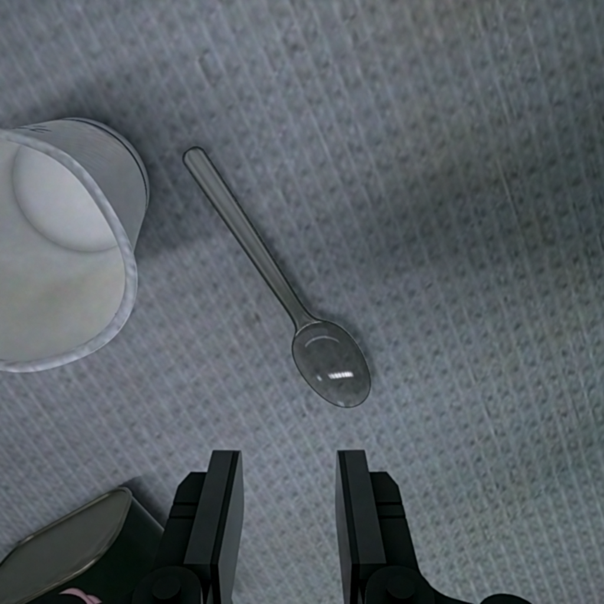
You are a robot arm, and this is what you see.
Input: What distance separates the spot at (x=28, y=103) from the camera? Tell me briefly.
Output: Its depth is about 23.1 centimetres.
Input: Between the spot at (x=53, y=30) and the spot at (x=232, y=321), what's closest to the camera? Tell me briefly.
Output: The spot at (x=53, y=30) is closer to the camera.
Input: What is the distance between the spot at (x=191, y=226) and the spot at (x=110, y=6), measured point to point? Tell me briefly.
Output: Estimated: 8.6 centimetres.
